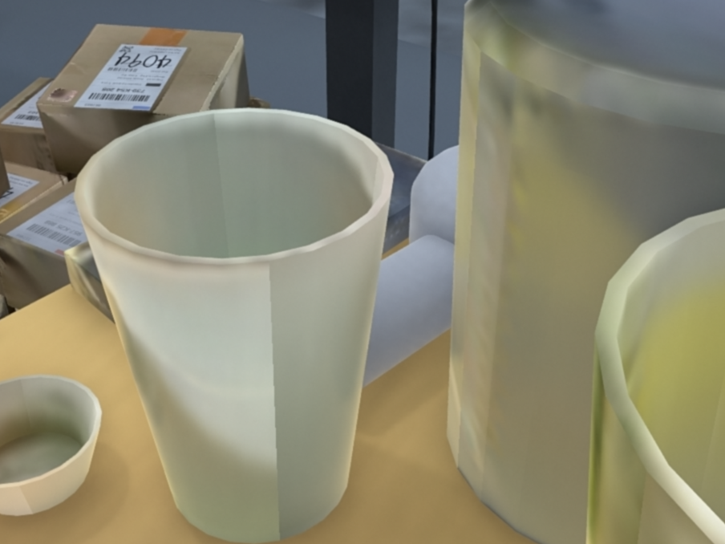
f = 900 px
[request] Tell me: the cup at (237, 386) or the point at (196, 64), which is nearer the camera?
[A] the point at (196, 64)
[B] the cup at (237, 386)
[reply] [B]
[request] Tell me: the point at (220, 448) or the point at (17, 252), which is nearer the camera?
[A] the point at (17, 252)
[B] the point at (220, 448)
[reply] [B]
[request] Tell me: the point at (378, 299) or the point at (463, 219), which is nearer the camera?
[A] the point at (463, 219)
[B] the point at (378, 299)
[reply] [A]
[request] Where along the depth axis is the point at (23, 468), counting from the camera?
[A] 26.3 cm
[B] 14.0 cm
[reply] [A]
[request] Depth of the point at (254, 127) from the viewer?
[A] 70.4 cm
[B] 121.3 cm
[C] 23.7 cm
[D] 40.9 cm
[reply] [C]
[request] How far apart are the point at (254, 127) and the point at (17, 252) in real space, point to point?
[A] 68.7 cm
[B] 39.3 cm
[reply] [A]
